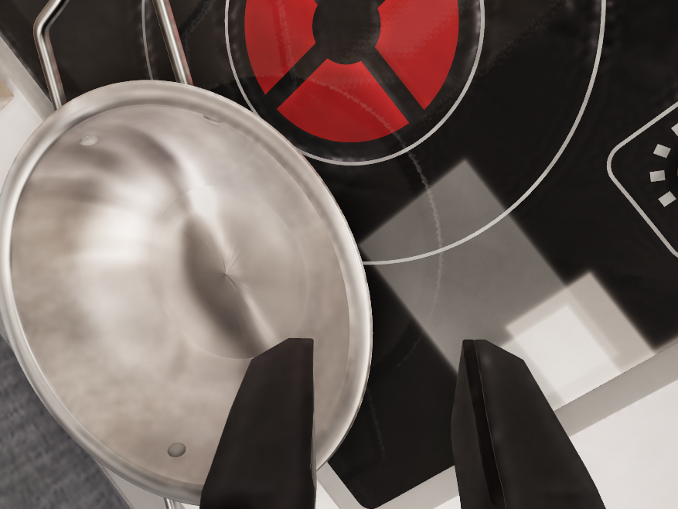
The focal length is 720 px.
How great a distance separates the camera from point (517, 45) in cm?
14.7

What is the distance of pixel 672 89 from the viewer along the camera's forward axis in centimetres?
13.8

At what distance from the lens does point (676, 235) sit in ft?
0.474

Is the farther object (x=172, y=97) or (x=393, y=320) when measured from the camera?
(x=393, y=320)

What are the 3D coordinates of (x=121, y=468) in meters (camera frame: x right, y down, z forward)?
(-0.053, 0.053, 0.177)

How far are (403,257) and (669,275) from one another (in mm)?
56

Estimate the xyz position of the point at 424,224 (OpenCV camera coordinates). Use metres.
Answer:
(0.020, -0.007, 0.163)

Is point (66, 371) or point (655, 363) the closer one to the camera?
point (655, 363)

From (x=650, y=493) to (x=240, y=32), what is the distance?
0.466 ft

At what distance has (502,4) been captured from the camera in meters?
0.146

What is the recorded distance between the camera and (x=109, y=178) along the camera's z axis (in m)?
0.181

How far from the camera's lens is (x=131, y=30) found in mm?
179

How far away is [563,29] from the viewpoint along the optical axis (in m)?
0.143

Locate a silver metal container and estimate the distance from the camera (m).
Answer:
(142, 285), 0.194 m

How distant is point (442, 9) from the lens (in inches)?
5.91

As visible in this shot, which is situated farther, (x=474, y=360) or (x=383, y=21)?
(x=383, y=21)

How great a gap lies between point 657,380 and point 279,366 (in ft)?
0.273

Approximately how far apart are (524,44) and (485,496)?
0.089 metres
